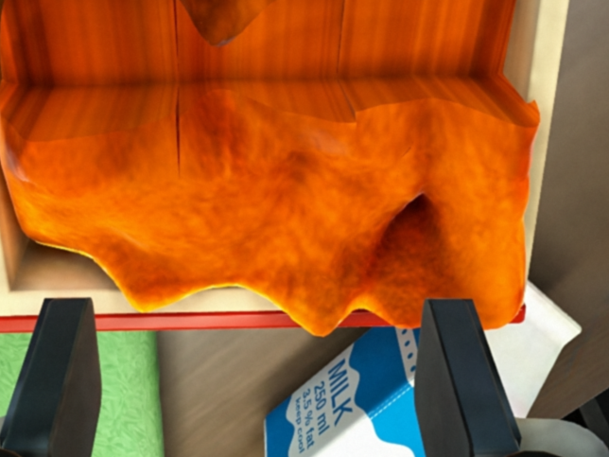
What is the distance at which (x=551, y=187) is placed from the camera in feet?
1.01

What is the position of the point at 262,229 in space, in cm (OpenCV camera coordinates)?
(-0.8, 0.0, 19.4)

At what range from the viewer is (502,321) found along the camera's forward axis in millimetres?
187

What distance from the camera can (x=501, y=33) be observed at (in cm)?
19.8

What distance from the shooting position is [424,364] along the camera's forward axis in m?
0.16

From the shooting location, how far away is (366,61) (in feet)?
0.65

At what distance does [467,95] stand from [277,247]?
47 mm

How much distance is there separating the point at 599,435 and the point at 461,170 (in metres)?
0.41

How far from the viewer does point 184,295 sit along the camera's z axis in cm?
19.7

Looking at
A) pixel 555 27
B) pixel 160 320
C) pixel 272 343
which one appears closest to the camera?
pixel 555 27

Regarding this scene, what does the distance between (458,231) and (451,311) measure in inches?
1.68

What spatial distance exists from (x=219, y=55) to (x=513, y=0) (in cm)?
5.8

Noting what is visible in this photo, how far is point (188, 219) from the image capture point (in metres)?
0.19

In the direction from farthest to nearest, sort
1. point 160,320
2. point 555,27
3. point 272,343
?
point 272,343 > point 160,320 > point 555,27

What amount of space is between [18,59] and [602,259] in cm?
20.4

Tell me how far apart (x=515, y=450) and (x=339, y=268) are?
0.08 metres

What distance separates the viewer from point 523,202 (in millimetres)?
184

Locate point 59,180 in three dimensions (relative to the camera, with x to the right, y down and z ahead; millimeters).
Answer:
(-44, -9, 176)

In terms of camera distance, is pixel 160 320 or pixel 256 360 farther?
pixel 256 360

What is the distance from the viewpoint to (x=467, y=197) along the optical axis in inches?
7.42

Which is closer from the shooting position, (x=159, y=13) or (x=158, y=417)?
(x=159, y=13)

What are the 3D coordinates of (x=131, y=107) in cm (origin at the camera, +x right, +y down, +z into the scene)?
(-3.3, -2.3, 18.7)

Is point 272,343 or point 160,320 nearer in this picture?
point 160,320
